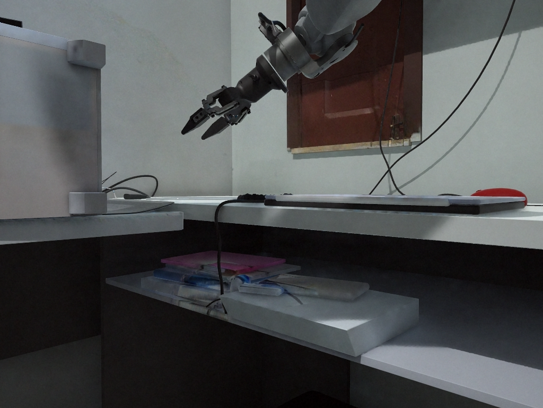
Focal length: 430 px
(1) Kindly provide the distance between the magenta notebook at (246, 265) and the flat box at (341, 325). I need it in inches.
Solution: about 14.5 inches
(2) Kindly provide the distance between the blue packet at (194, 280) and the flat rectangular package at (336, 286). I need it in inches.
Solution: about 11.9 inches
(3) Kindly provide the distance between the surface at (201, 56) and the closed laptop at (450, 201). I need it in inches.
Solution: about 51.0 inches
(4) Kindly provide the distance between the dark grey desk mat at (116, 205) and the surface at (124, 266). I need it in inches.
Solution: about 11.8 inches
